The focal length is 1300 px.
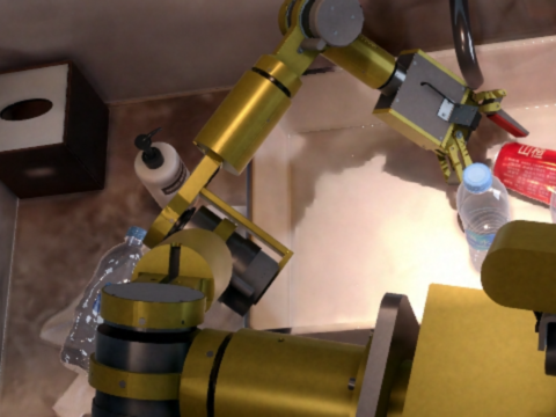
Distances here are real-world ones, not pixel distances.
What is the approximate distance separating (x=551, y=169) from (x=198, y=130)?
551mm

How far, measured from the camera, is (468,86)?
160.4 centimetres

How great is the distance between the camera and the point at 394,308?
1.038 meters

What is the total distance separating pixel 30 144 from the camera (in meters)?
1.838

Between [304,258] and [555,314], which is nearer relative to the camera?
[555,314]

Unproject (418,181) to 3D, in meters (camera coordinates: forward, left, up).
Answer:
(1.778, -0.192, 0.037)

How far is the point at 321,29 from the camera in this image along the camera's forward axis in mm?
1467

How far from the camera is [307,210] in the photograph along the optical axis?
1793 millimetres

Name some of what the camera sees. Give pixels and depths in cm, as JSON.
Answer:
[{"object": "black tap spout", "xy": [465, 35], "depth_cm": 156.7}]

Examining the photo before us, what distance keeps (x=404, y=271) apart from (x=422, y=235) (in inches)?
2.24

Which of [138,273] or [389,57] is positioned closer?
[138,273]

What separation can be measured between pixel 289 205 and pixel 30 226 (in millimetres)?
419

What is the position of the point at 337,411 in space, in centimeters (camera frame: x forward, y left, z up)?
(104.7, -4.8, -16.3)

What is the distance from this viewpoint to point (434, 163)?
5.845 ft

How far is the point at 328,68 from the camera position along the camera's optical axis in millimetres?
1753

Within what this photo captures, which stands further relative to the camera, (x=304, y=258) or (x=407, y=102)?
(x=304, y=258)

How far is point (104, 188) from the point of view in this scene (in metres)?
1.950

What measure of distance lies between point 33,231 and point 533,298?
1.247 m
